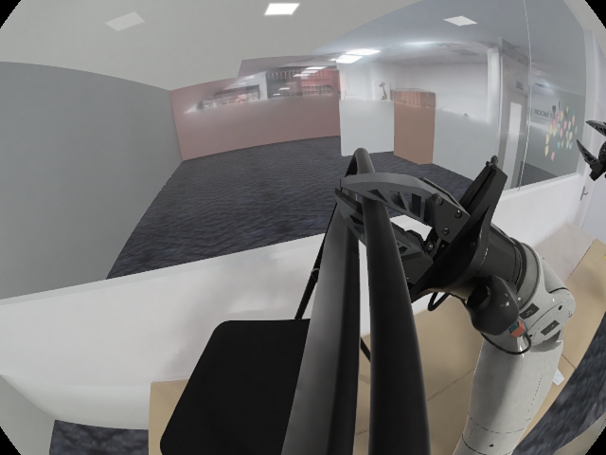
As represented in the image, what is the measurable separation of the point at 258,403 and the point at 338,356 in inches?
13.97

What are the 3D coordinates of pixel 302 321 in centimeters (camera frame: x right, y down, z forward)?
(-0.1, 20.4, 51.4)

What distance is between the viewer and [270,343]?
481 mm

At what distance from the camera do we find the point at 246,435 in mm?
303

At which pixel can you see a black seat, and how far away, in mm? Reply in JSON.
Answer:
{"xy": [275, 390], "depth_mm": 378}

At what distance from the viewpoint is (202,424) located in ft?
1.079

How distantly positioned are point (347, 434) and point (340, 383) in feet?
0.087

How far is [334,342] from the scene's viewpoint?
13.3 centimetres

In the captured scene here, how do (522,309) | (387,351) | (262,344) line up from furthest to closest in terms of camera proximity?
(262,344), (522,309), (387,351)

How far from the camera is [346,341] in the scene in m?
0.123

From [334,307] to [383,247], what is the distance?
0.074m

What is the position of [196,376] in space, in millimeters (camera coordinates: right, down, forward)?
(-227, 318, 433)

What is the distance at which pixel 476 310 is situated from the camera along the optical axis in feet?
0.421

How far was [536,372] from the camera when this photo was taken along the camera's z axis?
145 mm

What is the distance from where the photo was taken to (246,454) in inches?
10.65

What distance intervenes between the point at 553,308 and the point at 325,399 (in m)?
0.234

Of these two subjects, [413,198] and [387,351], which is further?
[413,198]

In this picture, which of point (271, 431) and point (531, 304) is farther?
point (271, 431)
